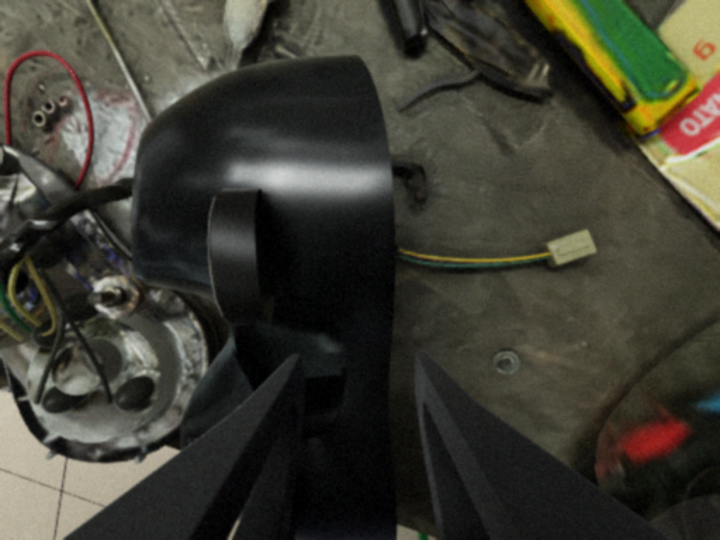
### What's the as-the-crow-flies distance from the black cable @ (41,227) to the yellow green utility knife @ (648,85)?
The distance of the black cable @ (41,227) from the yellow green utility knife @ (648,85) is about 11.2 in.

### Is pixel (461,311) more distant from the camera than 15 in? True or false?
false

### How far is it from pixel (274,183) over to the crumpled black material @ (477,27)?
The distance from pixel (274,183) to the crumpled black material @ (477,27) is 6.0 in.

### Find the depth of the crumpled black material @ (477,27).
Along the camera's viewing axis, the crumpled black material @ (477,27) is 6.9 in out.

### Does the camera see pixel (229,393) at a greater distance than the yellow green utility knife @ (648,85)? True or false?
false

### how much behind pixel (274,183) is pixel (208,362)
Compared with pixel (274,183), pixel (208,362) is farther from the lens by 4.5 in.

